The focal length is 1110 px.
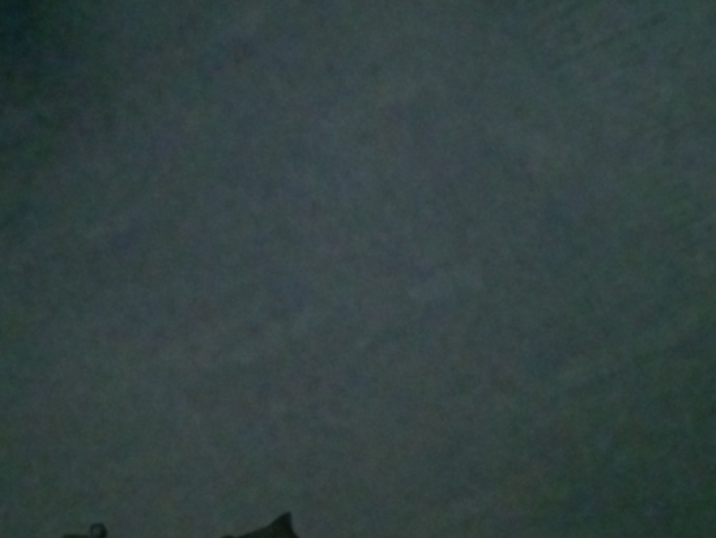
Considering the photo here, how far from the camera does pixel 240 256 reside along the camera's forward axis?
0.608ft

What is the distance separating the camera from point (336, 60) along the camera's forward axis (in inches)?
6.70

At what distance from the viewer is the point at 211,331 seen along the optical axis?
0.192 m

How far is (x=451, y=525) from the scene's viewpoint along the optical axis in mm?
211

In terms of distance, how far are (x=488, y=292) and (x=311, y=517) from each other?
5.8 centimetres

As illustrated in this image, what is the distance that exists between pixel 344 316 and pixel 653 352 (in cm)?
5.3

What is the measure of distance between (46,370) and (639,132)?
10.9 cm

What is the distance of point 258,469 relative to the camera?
0.674ft

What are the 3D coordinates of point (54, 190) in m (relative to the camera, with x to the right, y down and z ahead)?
(-0.050, -0.013, 0.180)

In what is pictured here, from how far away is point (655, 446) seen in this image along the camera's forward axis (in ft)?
0.664

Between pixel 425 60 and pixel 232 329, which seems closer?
pixel 425 60

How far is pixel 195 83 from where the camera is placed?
17.2 cm

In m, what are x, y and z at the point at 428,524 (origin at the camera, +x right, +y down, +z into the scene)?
(0.013, 0.048, 0.211)

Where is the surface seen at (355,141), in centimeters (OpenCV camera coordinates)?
(0.0, -2.0, 17.6)

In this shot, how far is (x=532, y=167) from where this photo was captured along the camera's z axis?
0.178m

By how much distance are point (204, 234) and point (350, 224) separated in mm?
24

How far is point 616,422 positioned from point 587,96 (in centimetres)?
6.1

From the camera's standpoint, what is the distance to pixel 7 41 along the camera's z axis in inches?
6.63

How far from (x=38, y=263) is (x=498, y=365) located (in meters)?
0.081
